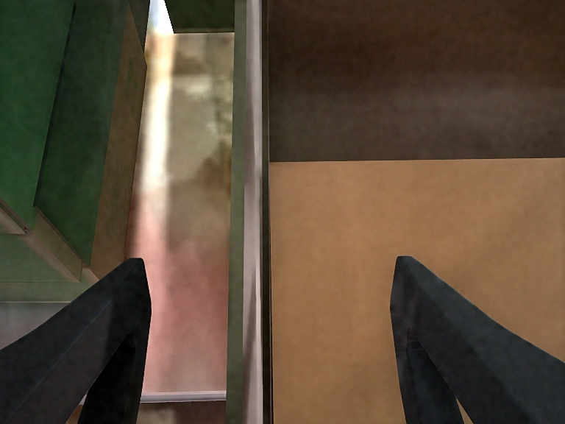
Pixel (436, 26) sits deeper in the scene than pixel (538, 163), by 0.096 m.
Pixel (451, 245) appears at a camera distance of 0.154 m.
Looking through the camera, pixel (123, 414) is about 0.098 m away.
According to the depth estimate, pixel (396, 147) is 0.223 m from the camera.
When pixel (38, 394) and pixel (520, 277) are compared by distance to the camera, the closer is pixel (38, 394).
